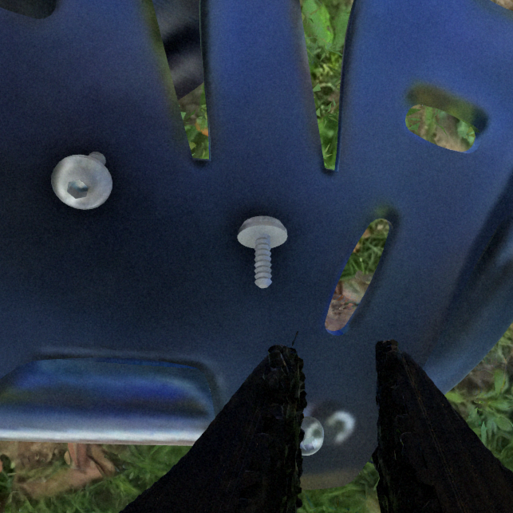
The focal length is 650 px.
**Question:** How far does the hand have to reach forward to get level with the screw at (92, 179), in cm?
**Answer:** The screw at (92, 179) is 3.6 cm ahead.

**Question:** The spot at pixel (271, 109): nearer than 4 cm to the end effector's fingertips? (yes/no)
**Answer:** No

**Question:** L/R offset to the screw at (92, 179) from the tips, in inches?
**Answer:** About 1.8 in left.

